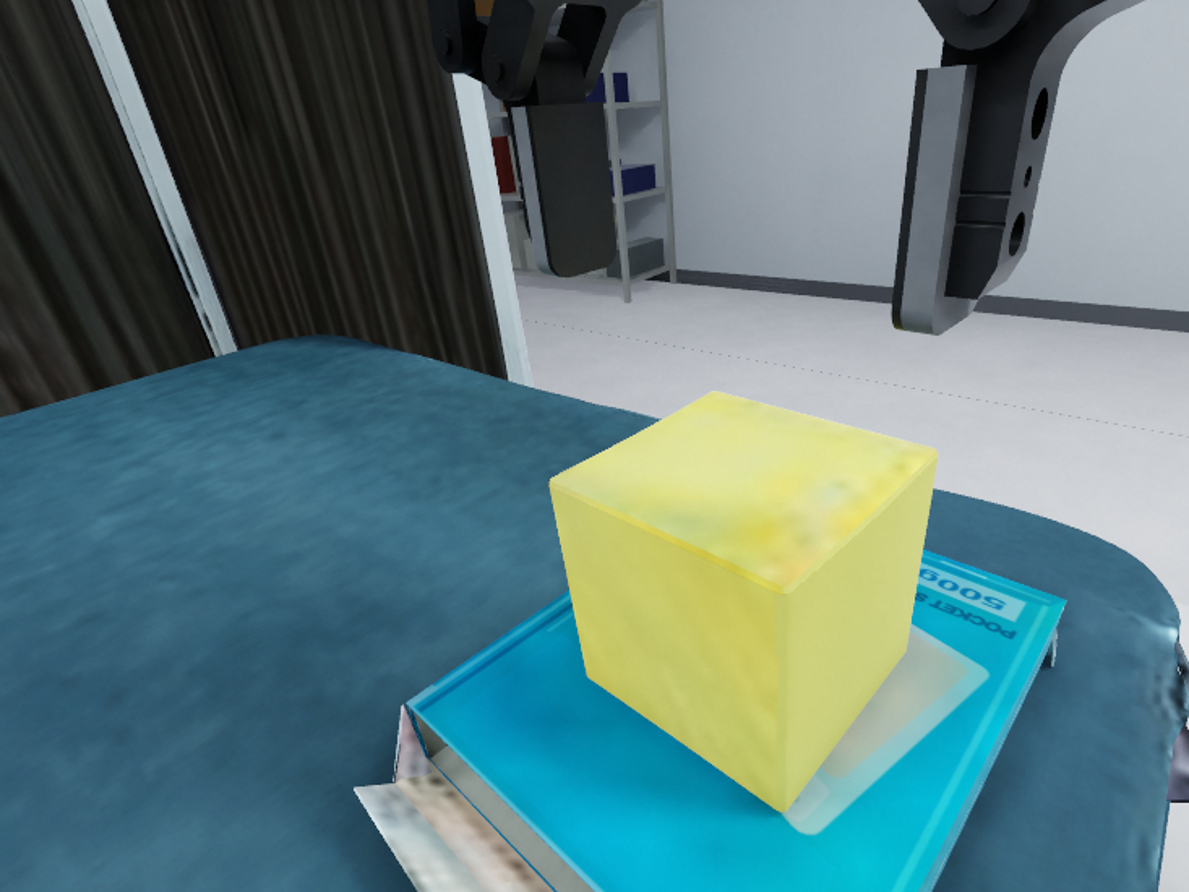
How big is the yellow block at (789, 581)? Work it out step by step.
True span ≈ 10.2 cm
Edges: (602, 450), (899, 659)
Apparent span = sqrt((899 - 602)^2 + (659 - 450)^2) = 363 px
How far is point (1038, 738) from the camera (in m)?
0.199
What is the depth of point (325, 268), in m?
0.931
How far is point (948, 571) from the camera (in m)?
0.230
